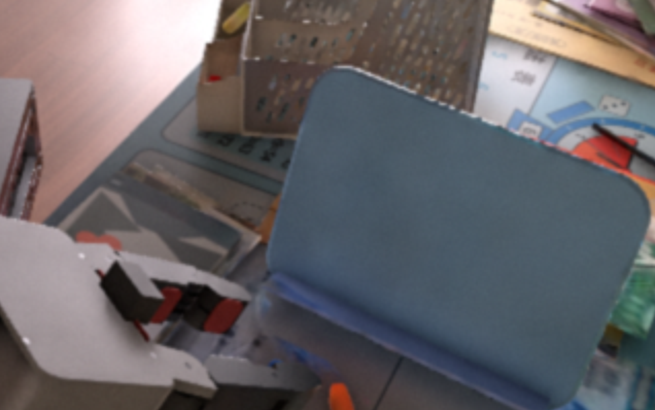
sensor-to-blue book stand near (394, 202) distance:
0.93 m
nearest pick (point (29, 122), point (73, 184)):
point (29, 122)
distance camera to point (464, 77):
1.12 m
